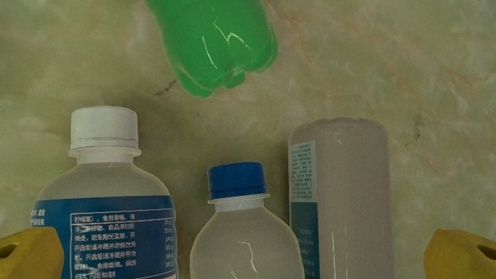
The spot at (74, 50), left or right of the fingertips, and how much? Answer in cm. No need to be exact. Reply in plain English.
To be in line with the spot at (74, 50), the fingertips should slide 9 cm to the left.
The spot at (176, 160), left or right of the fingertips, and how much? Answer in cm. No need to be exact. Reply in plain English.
To be in line with the spot at (176, 160), the fingertips should slide 3 cm to the left.
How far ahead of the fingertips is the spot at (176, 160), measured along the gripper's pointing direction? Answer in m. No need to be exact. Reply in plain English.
The spot at (176, 160) lies ahead of the gripper tips, along the gripper axis, by 0.12 m.
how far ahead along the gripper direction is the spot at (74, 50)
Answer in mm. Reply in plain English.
Along the gripper's pointing direction, the spot at (74, 50) lies ahead of the fingertips by 148 mm.
